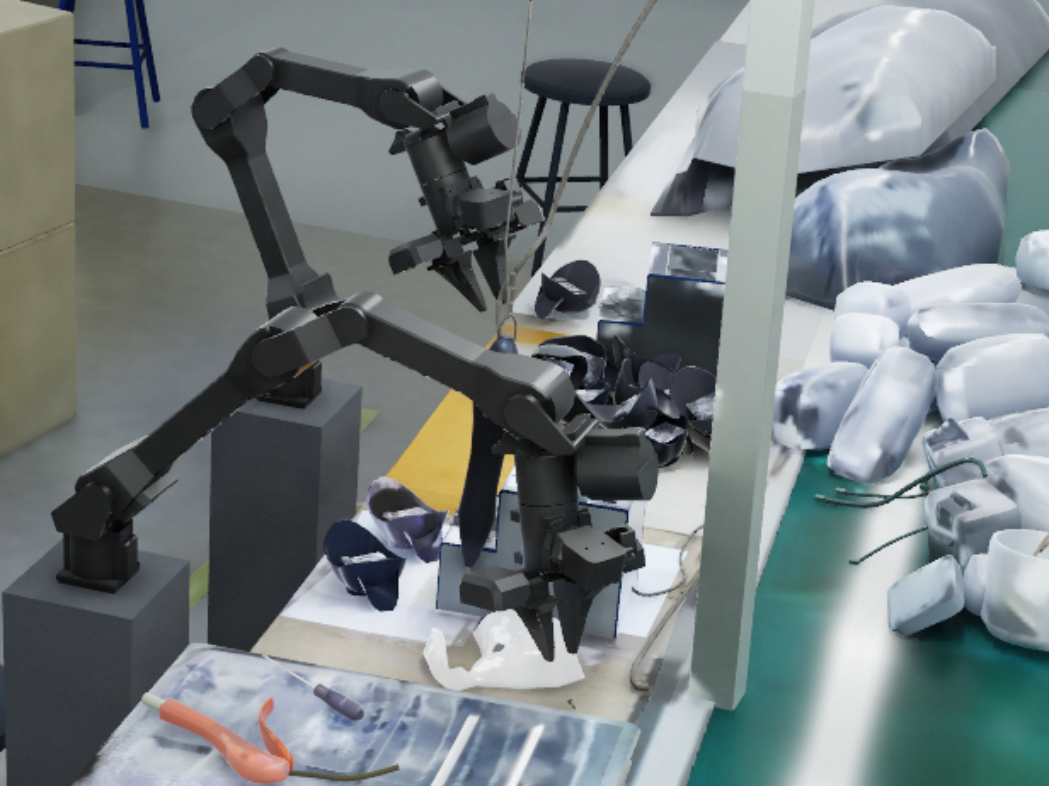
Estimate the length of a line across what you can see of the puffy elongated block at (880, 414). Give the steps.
Real size ≈ 8.8 cm
Edges: (853, 401), (917, 433)
Apparent size = √((917 − 853)² + (433 − 401)²) = 72 px
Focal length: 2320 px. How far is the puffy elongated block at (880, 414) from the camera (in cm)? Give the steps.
Distance = focal length × real size ÷ apparent size = 2320 × 8.8 ÷ 72 = 283.6 cm
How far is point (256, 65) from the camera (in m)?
2.658
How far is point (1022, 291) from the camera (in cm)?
322.4
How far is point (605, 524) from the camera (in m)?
2.297
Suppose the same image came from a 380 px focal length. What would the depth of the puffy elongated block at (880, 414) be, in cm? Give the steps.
Distance = focal length × real size ÷ apparent size = 380 × 8.8 ÷ 72 = 46.4 cm
